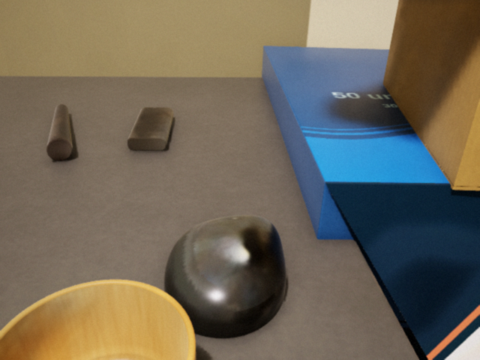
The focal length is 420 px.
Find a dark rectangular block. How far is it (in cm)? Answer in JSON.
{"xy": [160, 119], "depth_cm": 50.9}
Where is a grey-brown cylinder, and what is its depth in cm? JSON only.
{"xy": [58, 153], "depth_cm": 43.5}
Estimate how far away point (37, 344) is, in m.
0.19
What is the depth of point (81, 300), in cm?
19.4
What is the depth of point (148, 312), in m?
0.20
